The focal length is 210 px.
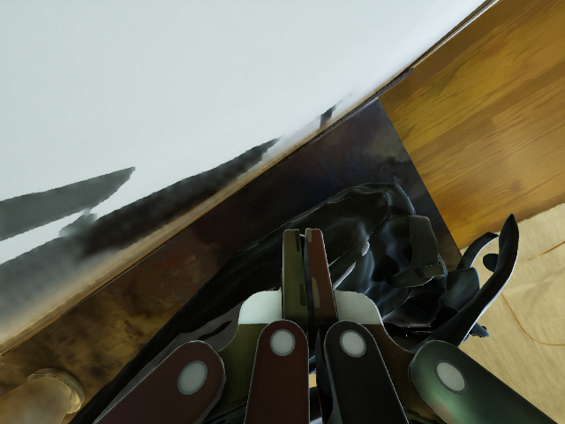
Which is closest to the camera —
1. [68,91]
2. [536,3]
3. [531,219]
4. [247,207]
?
[68,91]

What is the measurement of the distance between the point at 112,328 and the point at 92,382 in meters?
0.237

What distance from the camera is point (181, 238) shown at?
0.406 meters

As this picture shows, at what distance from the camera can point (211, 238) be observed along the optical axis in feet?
1.299

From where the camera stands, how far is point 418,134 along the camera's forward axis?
3.167 feet

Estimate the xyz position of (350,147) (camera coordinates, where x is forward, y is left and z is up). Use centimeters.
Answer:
(31.7, -10.1, 9.6)

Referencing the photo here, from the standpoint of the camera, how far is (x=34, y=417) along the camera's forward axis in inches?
19.76

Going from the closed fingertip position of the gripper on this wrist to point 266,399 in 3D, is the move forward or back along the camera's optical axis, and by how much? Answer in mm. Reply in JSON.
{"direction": "back", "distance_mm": 52}

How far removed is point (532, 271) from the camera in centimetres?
105.7

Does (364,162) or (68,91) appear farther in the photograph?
(364,162)

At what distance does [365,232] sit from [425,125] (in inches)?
41.41

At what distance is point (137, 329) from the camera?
1.635ft

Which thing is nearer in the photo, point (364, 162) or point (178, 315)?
point (178, 315)

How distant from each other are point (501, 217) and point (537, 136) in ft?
1.208

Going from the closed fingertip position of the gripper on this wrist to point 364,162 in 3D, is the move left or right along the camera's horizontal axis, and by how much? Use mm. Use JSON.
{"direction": "right", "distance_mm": 116}

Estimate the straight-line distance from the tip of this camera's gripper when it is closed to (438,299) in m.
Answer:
0.216

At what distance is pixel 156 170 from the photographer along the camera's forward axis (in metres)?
0.100

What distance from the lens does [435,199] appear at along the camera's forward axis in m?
1.035

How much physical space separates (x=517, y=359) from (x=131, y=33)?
6.566 ft

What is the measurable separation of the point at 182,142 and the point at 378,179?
0.302 meters

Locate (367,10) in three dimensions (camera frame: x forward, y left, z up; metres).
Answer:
(0.085, -0.034, 0.081)

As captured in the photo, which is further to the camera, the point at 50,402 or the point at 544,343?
the point at 544,343

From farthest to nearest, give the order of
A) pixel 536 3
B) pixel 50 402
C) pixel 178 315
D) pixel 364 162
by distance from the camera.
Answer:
pixel 536 3, pixel 50 402, pixel 364 162, pixel 178 315

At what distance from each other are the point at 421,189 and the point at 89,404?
465 mm

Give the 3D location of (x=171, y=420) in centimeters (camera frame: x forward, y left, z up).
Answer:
(3.8, 2.0, -3.7)

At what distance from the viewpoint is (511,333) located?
1170 millimetres

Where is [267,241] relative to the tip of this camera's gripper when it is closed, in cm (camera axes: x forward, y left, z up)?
(13.3, 2.4, -1.6)
